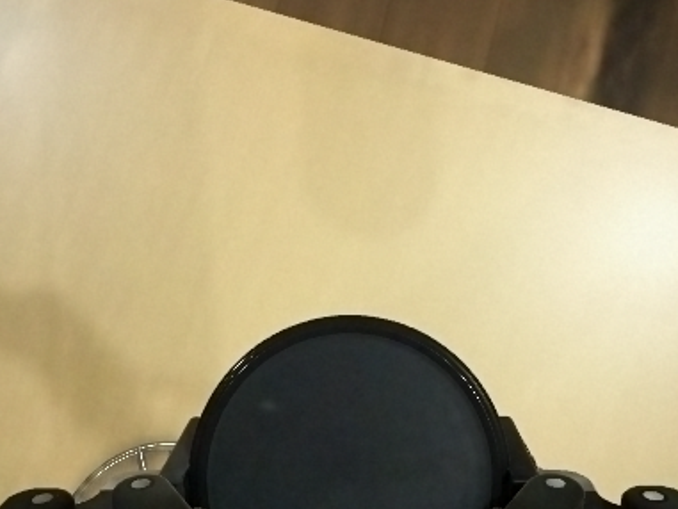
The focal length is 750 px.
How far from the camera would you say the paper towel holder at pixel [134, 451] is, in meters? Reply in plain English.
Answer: Estimated at 0.412 meters.
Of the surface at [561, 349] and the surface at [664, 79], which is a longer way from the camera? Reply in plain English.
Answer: The surface at [664, 79] lies farther out.
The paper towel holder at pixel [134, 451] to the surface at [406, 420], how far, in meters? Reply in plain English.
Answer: About 0.285 meters, straight-line.
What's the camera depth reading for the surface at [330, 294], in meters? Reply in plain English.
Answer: That's 0.430 meters.
